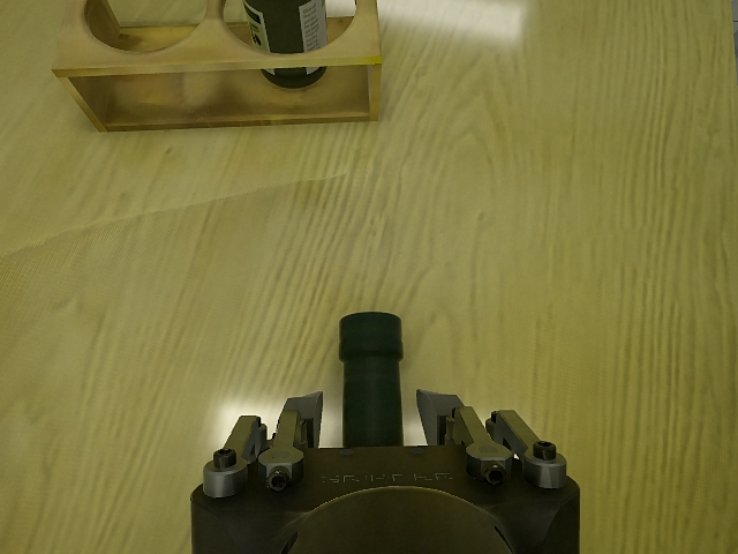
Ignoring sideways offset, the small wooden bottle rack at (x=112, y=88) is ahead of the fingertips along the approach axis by nine centimetres.
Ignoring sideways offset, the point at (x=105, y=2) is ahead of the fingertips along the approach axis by nine centimetres.
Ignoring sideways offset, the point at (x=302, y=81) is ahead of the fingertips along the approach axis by eight centimetres.
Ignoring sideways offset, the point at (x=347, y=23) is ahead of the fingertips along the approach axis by twelve centimetres.
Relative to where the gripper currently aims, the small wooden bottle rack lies sixteen centimetres left and eighteen centimetres up.
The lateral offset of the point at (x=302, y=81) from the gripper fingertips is four centimetres left.
